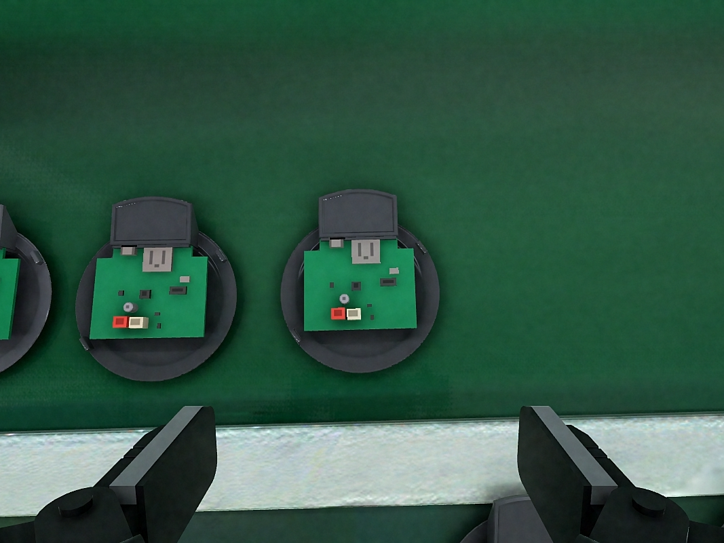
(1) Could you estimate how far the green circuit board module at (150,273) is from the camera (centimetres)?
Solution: The z-distance from the camera to the green circuit board module at (150,273) is 24.2 cm.
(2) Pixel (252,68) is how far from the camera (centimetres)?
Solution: The range from the camera to pixel (252,68) is 27.9 cm.
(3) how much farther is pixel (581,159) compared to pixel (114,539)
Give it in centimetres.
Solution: The front-to-back separation from pixel (114,539) back to pixel (581,159) is 19.3 cm.
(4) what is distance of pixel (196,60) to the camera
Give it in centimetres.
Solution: The distance from the camera to pixel (196,60) is 28.1 cm.
